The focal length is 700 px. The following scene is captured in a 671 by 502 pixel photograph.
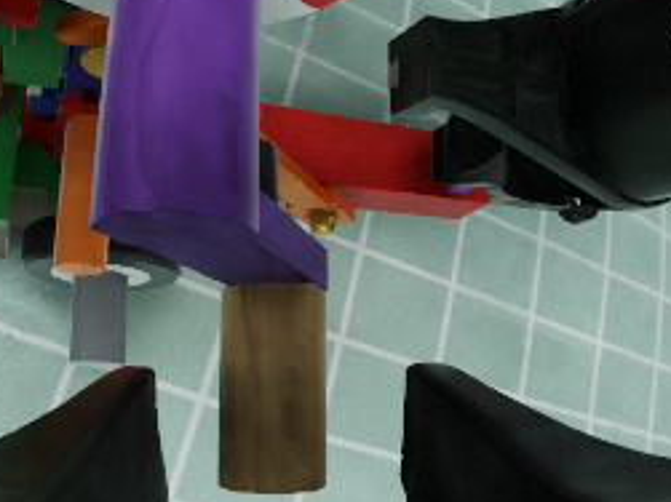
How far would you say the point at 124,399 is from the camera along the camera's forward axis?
0.080 meters

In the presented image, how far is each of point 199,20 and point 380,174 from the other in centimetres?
18.8

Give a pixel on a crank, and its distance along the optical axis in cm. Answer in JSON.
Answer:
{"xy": [183, 36], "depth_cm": 6.9}

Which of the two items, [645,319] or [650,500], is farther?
[645,319]

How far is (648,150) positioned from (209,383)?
16.5cm

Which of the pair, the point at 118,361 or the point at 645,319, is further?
the point at 645,319

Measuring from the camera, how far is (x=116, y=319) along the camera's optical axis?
204mm

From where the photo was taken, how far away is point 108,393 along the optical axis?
8.1 centimetres

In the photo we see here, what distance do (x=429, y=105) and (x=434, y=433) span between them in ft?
0.292

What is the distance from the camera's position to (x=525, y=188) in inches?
7.57

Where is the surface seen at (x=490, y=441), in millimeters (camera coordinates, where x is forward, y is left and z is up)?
(71, -16, -20)

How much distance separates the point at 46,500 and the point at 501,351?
10.91 inches

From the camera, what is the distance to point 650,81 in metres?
0.147

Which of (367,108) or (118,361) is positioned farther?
(367,108)

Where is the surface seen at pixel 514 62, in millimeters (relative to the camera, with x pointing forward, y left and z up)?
(164, -45, 45)

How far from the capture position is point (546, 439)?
0.227 feet

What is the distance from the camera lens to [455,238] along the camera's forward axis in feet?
1.020

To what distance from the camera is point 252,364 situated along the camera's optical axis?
98mm
